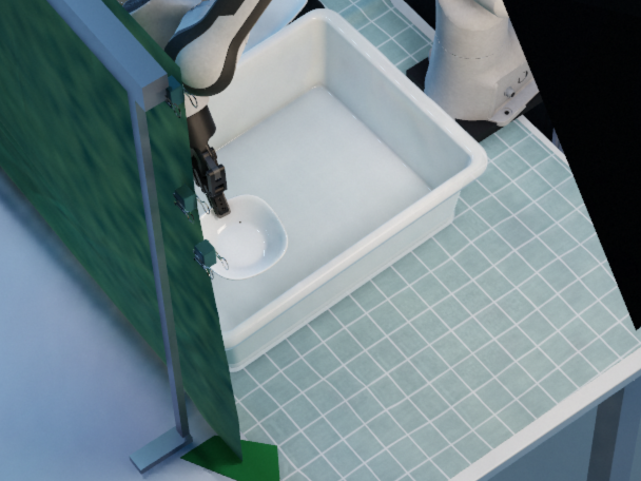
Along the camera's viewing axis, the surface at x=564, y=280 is 11.6 ft out.
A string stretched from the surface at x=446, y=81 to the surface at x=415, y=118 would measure 0.4 ft.
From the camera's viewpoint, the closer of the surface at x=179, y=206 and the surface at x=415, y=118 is the surface at x=179, y=206.
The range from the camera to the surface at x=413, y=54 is 12.5 ft.
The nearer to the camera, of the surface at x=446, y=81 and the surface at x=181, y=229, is the surface at x=181, y=229.
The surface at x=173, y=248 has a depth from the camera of 10.2 ft.
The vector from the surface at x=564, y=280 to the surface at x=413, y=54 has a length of 1.6 ft.
